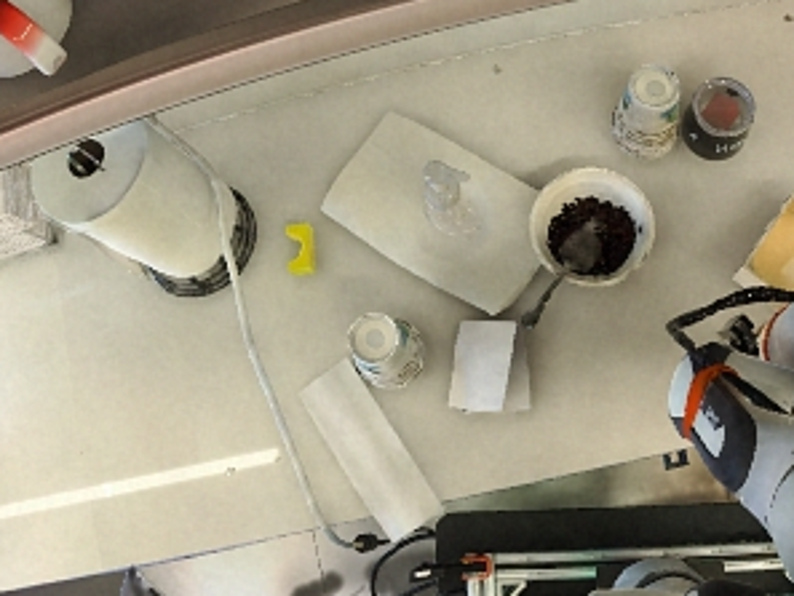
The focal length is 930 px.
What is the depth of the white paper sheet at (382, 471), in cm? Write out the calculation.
Physical size ≈ 23.3 cm
Edge pixels: (320, 375), (417, 526)
Size in the image = √((417 - 320)² + (526 - 375)²) = 179 px
Distance from the camera = focal length × physical size / size in the image = 930 × 23.3 / 179 = 121.1 cm
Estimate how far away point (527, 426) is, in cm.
117.8
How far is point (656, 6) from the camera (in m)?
1.187
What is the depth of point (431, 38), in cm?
116.6
